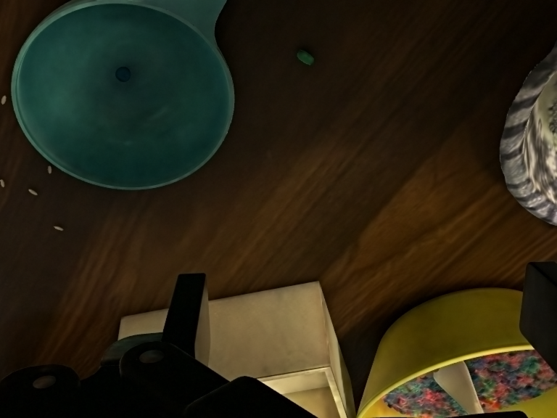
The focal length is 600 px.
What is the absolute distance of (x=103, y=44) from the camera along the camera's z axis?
24.8 centimetres

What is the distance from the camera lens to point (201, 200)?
32.3 cm

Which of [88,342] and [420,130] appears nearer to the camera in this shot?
[420,130]

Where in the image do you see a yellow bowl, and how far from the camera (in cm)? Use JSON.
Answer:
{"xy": [463, 333], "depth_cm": 34.2}

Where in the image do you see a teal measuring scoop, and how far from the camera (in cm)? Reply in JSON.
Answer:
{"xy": [60, 115], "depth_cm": 25.1}

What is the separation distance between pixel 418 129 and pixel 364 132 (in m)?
0.027

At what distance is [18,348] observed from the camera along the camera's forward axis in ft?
1.354

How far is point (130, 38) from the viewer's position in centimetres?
24.8

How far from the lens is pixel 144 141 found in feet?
0.876

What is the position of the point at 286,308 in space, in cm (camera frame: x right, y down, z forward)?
(0.5, 6.1, 36.7)

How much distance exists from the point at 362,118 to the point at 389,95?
17mm

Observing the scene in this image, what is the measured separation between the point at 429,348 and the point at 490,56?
0.166 meters

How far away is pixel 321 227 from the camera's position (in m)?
0.344

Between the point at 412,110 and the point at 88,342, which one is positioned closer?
the point at 412,110

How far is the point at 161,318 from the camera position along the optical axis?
384mm

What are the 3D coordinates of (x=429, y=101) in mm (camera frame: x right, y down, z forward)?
(72, -51, 286)

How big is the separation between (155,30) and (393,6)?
9.9 centimetres

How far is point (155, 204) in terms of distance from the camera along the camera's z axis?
1.061 feet
